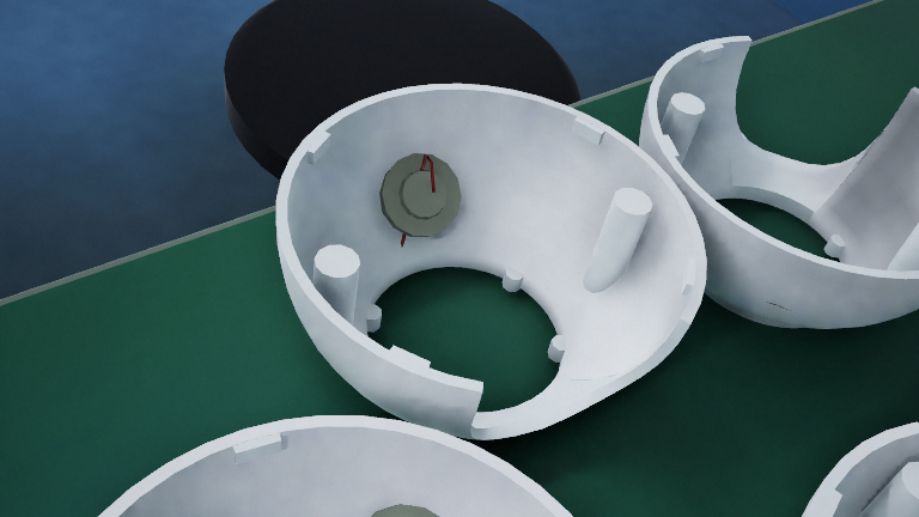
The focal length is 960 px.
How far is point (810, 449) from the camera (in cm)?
19.0
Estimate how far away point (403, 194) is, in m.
0.196
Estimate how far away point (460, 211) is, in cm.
20.6
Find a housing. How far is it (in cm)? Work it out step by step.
Location: (566, 230)
Endpoints: (402, 88), (574, 414)
Apparent span = sqrt((574 - 402)**2 + (414 - 88)**2) = 369 px
Physical span ~ 7.1 cm
Distance from the camera = focal length * physical span / apparent span = 960 * 7.1 / 369 = 18.5 cm
